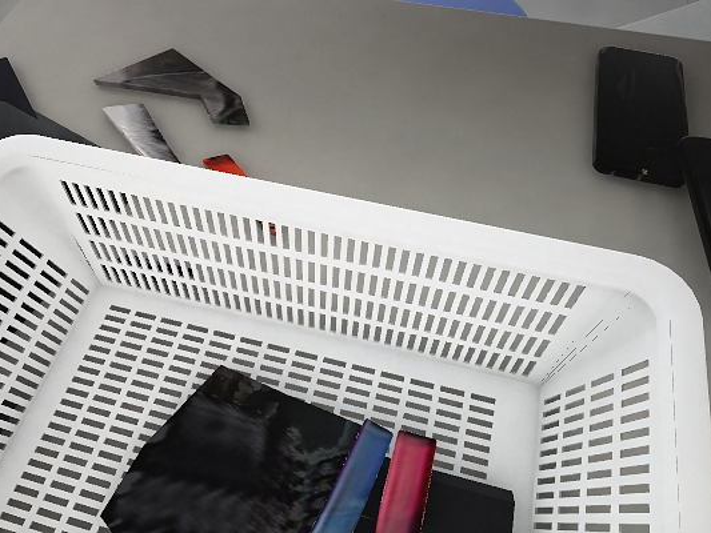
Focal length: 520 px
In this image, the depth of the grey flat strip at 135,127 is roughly 442mm.
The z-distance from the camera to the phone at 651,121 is 450mm.
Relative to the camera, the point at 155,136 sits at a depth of 437mm.
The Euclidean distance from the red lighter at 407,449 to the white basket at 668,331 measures 144mm.
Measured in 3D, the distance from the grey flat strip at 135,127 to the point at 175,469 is 295mm.
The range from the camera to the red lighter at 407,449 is 291mm.
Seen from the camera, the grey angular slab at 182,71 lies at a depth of 482mm.
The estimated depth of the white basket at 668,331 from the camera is 240mm.
